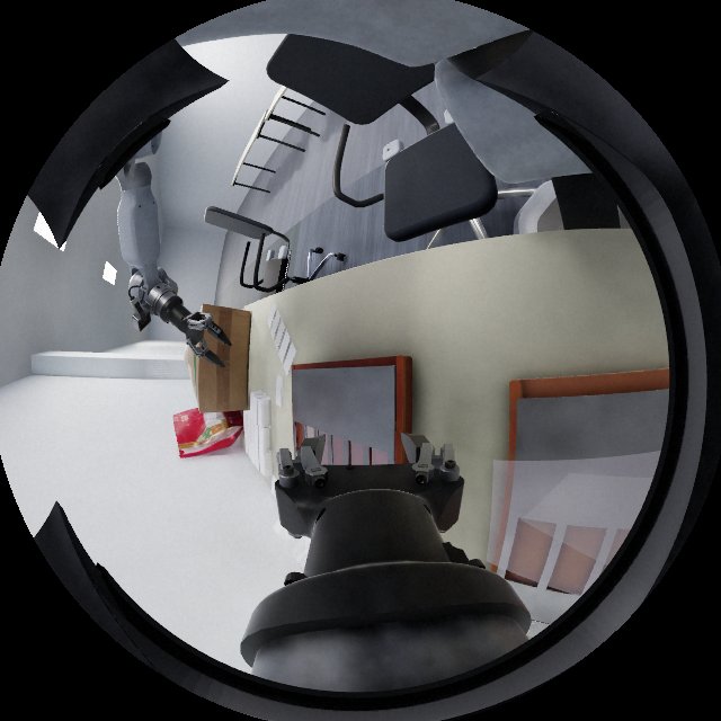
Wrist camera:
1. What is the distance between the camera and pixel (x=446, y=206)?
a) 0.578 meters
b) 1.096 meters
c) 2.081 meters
a
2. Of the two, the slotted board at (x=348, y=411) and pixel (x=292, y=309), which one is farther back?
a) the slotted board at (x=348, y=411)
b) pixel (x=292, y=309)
b
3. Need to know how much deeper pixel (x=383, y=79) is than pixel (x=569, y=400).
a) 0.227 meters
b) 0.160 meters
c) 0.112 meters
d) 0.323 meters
d
